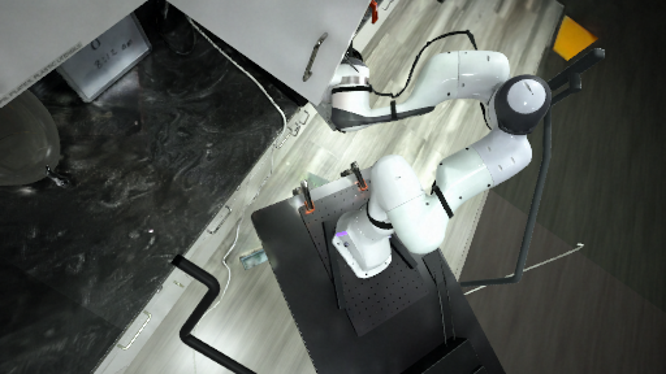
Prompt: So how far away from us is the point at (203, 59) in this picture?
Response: 117.3 centimetres.

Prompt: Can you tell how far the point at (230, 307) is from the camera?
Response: 172.7 centimetres.

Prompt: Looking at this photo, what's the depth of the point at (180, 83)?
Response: 111.8 centimetres.

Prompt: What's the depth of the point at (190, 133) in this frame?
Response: 107.5 centimetres.

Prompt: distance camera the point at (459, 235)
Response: 229.5 centimetres.

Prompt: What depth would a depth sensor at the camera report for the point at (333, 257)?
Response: 108.7 centimetres.

